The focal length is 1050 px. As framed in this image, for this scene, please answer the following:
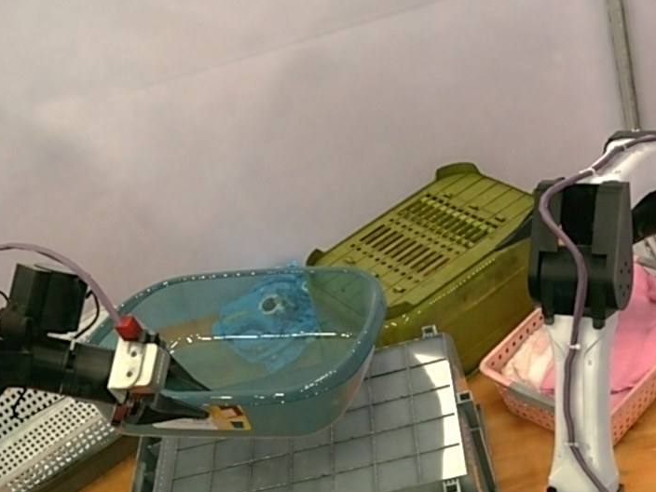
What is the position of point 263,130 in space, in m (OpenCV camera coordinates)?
(-0.102, -0.183, 1.689)

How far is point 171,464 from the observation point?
1302 mm

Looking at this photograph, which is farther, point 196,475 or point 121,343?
point 196,475

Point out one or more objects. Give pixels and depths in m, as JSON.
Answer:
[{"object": "grey crate", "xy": [425, 461], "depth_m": 1.178}]

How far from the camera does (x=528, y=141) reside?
1727mm

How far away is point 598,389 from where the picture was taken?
1.04m

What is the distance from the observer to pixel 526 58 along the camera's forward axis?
1.65m

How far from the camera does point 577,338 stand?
1.03 m

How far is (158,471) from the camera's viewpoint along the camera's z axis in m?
1.30

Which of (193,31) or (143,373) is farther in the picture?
(193,31)

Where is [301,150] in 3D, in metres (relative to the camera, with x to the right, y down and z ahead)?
(-0.042, -0.154, 1.712)

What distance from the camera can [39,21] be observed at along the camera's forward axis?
157.3cm

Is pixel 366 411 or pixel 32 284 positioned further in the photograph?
pixel 366 411

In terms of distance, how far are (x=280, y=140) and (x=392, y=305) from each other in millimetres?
390

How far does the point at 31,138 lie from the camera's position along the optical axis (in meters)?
1.67

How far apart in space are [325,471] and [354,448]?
4.4 cm

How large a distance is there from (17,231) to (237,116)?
16.51 inches

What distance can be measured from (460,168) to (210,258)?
1.507 feet
